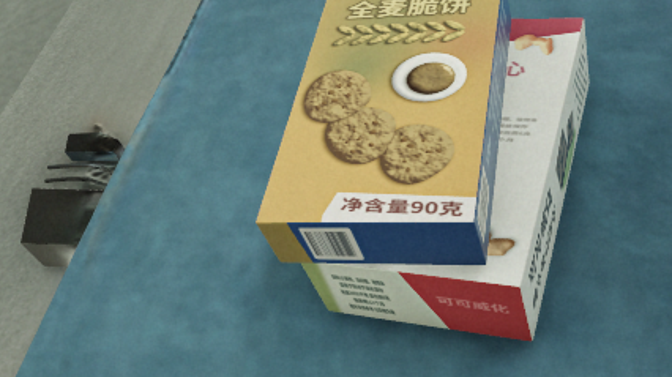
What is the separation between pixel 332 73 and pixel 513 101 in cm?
8.4

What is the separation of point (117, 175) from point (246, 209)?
9.7 cm

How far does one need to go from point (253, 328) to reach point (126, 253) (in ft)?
0.324

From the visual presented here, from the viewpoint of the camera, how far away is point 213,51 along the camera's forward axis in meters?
0.542

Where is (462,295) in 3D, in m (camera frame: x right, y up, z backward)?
(0.052, -0.044, -0.336)

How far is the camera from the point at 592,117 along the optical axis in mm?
416

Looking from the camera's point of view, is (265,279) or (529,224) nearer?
(529,224)

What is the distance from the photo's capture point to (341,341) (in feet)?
1.239

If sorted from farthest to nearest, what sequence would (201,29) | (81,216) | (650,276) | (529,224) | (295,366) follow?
(81,216) → (201,29) → (295,366) → (650,276) → (529,224)

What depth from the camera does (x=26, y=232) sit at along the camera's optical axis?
1481 mm

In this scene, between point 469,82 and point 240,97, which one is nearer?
point 469,82

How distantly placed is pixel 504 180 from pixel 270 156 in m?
0.160

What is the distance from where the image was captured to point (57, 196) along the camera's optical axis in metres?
1.517

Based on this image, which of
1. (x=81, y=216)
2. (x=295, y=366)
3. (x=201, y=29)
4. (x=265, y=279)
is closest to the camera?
(x=295, y=366)

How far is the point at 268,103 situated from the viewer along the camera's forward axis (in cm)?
49.4

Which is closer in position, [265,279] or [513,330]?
[513,330]

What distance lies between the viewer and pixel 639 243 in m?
0.365

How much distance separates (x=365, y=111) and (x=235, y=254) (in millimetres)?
119

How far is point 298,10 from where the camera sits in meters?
0.542

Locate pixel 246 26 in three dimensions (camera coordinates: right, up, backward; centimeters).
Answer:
(-6.0, 10.9, -54.8)

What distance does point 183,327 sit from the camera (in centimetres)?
40.9

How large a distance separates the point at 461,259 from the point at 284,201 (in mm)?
75

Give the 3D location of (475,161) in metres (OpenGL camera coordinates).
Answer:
(0.055, 0.010, -0.320)
